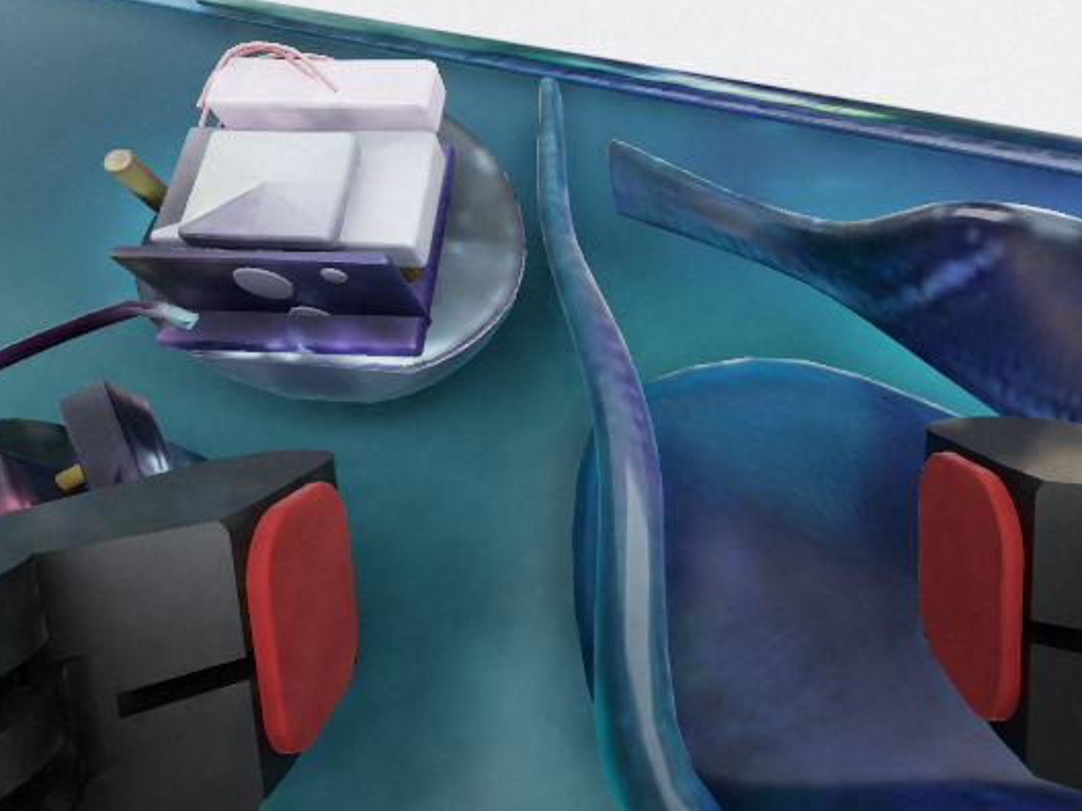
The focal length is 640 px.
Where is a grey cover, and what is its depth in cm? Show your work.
Pixel: (361, 283)
Opposite edges: (147, 205), (526, 247)
Size in pixels = sqrt((526 - 147)^2 + (247 - 205)^2) = 381 px
Real size: about 8.8 cm
Distance from the camera = focal length * real size / size in pixels = 640 * 8.8 / 381 = 14.8 cm
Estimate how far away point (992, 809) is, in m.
0.124
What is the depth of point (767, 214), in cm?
14.4
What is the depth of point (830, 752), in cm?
12.8
